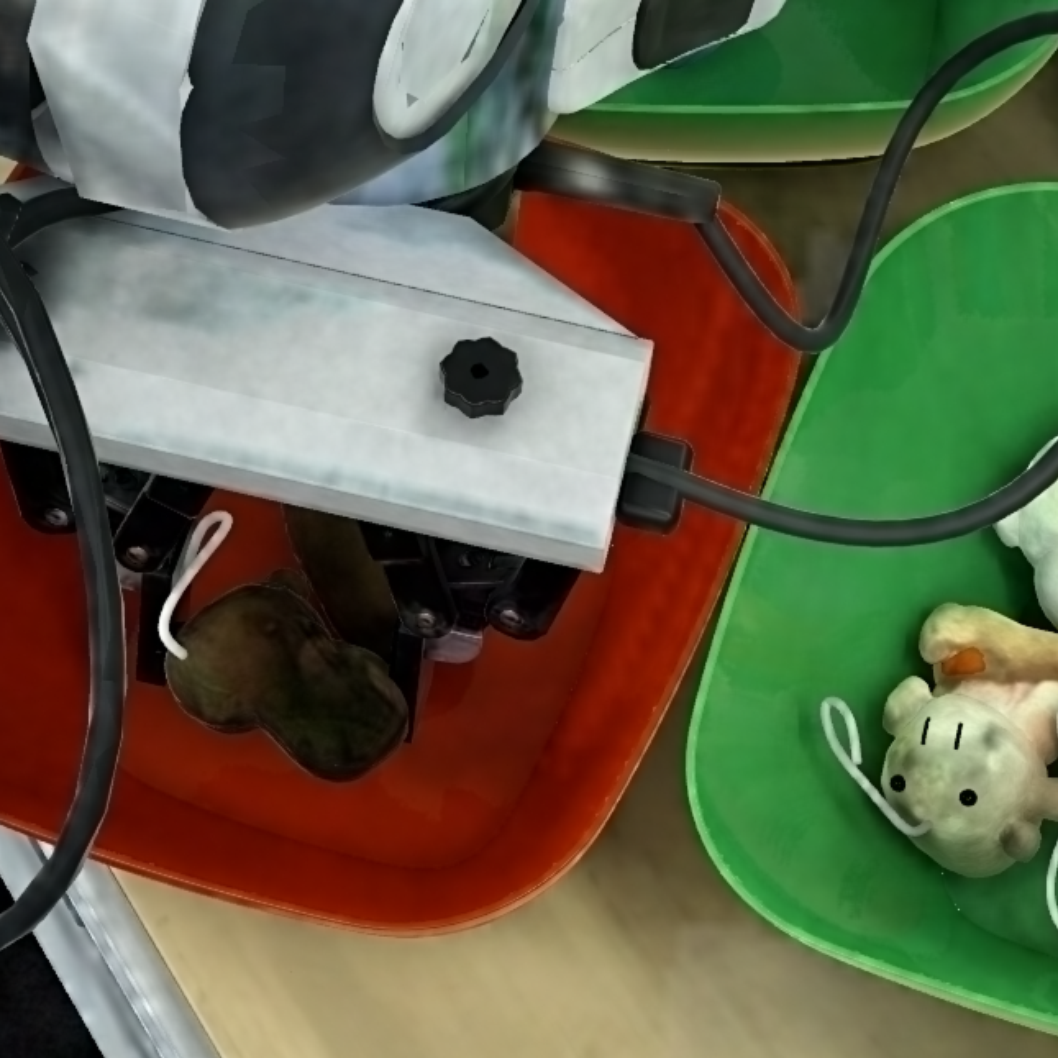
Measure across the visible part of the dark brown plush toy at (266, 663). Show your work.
Physical size ≈ 5.9 cm
Edge pixels: (175, 586), (383, 762)
Size in pixels = √((383 − 175)² + (762 − 586)²) = 272 px
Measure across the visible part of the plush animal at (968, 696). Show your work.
Physical size ≈ 5.8 cm
Edge pixels: (919, 847), (996, 611)
Size in pixels = √((996 − 919)² + (847 − 611)²) = 248 px
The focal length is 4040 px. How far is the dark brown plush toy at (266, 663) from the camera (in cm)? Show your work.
Distance from the camera = focal length × physical size / size in pixels = 4040 × 5.9 / 272 = 87.6 cm
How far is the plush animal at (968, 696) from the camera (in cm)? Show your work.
Distance from the camera = focal length × physical size / size in pixels = 4040 × 5.8 / 248 = 94.5 cm
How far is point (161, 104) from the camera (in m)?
0.610
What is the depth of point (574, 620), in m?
0.949
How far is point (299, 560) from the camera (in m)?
0.941
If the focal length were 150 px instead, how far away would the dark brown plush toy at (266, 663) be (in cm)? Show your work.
Distance from the camera = focal length × physical size / size in pixels = 150 × 5.9 / 272 = 3.3 cm
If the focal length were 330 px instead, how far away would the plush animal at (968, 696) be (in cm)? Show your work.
Distance from the camera = focal length × physical size / size in pixels = 330 × 5.8 / 248 = 7.7 cm
